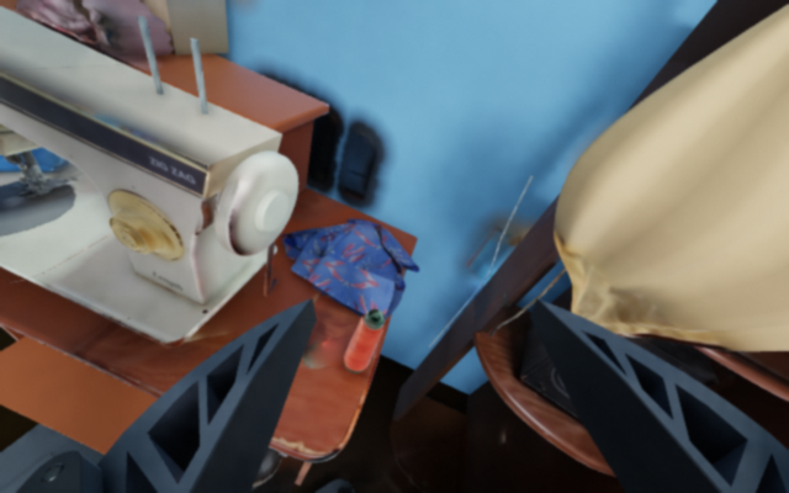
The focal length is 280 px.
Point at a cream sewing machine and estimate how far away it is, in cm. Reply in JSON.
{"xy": [178, 192], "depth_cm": 22.1}
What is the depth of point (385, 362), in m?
1.15
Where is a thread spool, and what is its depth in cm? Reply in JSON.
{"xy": [363, 356], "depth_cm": 34.4}
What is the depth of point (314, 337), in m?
0.40
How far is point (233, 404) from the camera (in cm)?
6.6
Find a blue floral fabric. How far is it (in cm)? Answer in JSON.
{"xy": [365, 279], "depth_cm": 48.7}
